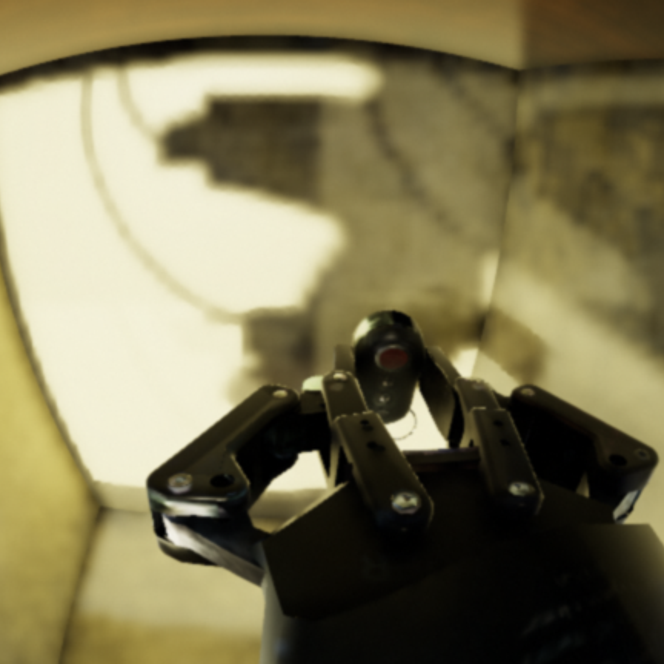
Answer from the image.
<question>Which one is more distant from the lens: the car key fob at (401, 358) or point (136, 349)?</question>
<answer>Point (136, 349)</answer>
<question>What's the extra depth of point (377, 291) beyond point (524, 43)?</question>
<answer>90 mm</answer>
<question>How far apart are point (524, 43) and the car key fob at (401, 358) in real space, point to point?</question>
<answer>135 mm</answer>
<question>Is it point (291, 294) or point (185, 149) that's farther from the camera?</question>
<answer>Point (291, 294)</answer>
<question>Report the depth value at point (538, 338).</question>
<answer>158 mm</answer>
